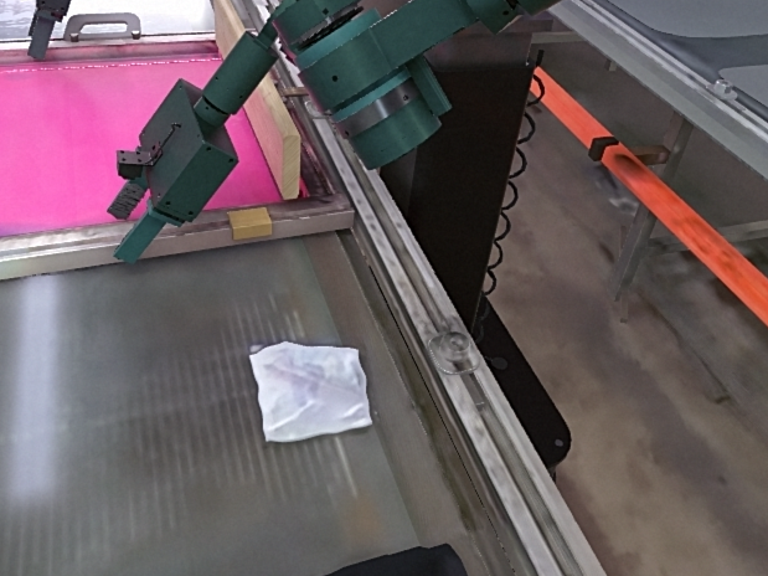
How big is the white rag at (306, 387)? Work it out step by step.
Actual size: about 10.6 cm
Opposite edges: (258, 397), (365, 377)
Size in pixels = sqrt((365 - 258)^2 + (397 - 377)^2) = 109 px
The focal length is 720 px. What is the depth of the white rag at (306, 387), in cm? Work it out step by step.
Distance = focal length * actual size / size in pixels = 720 * 10.6 / 109 = 70.0 cm
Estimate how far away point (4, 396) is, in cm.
66.2
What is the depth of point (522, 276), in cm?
209.4
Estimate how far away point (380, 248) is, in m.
0.85
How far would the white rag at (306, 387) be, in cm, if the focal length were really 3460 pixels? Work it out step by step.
Distance = focal length * actual size / size in pixels = 3460 * 10.6 / 109 = 336.5 cm
